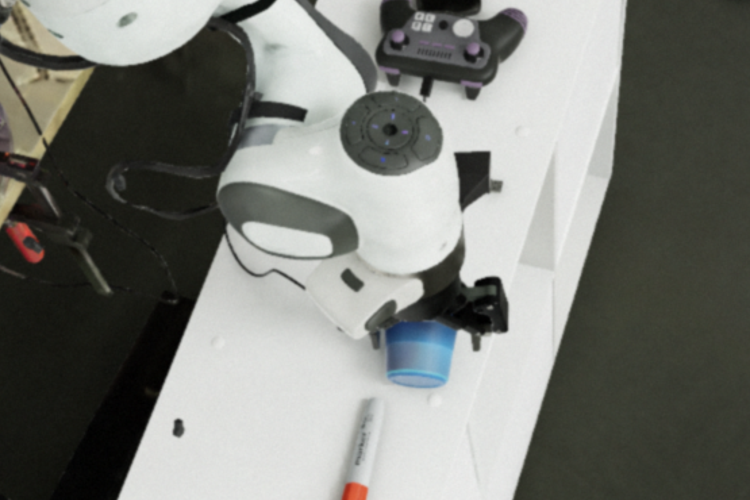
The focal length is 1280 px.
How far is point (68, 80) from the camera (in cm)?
127.1
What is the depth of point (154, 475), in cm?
122.6
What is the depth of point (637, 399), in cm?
178.0
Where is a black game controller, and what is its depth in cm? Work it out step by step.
Location: (485, 47)
Edge pixels: (382, 37), (509, 56)
Span in the image = √((509 - 382)² + (56 - 37)²) = 128 px
Real span ≈ 13.0 cm
Depth = focal length × real span / span in the image = 1280 × 13.0 / 128 = 130.0 cm
